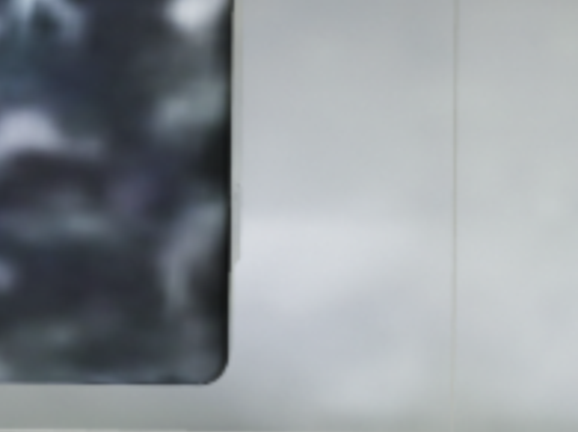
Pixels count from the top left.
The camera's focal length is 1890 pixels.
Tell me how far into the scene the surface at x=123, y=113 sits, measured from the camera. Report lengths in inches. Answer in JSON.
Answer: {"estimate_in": 10.0}
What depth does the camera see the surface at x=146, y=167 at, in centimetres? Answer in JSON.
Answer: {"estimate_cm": 25.4}
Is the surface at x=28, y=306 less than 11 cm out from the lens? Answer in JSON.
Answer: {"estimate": false}
